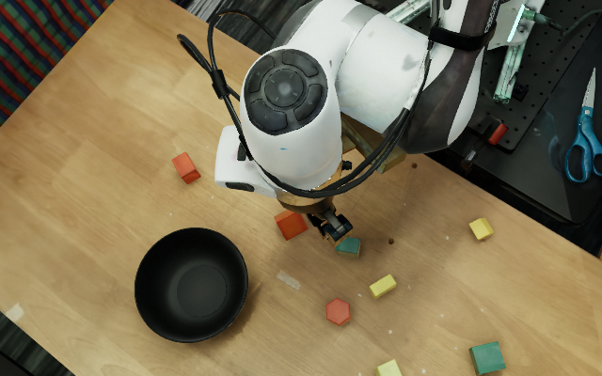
Q: Depth to the red hexagonal block located at (341, 310), please. A rough figure will do.
A: Approx. 94 cm.
Q: What is the depth value of the spot at (135, 235)? A rough figure will do.
A: Approx. 104 cm.
Q: If I'm looking through this camera, how far away is the spot at (160, 267)? A rough figure will do.
A: Approx. 99 cm.
Q: What's the spatial distance between the black bowl located at (207, 289) and the spot at (101, 277)? A rough figure will do.
A: Approx. 18 cm.
Q: From the camera's point of view, which is nearer: the spot at (28, 266) or the green block located at (490, 361)?
A: The green block located at (490, 361).
Q: Determine the distance from the yellow block located at (388, 279) to the red hexagonal block located at (341, 310). A rough figure will do.
A: Approx. 8 cm.
Q: How far off is the blue scissors located at (593, 143) from the green block located at (490, 361)? A rough figure will do.
A: Approx. 38 cm.
Q: The blue scissors located at (593, 143) closer than 160 cm to the lens?
A: Yes.
